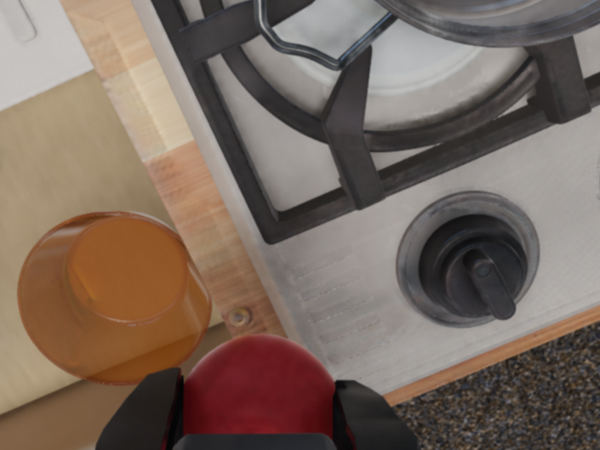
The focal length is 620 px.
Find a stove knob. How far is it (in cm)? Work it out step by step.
Position in the image: (471, 270)
Opposite edges: (418, 262), (527, 270)
Size in the image = √((527 − 418)² + (270 − 262)²) = 109 px
Real size ≈ 3.5 cm
Distance from the camera = focal length × real size / size in the image = 620 × 3.5 / 109 = 19.9 cm
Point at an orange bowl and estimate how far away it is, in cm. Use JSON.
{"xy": [151, 315], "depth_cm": 32.1}
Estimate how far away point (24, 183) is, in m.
0.30
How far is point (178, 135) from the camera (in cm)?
20.6
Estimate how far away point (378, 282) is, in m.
0.21
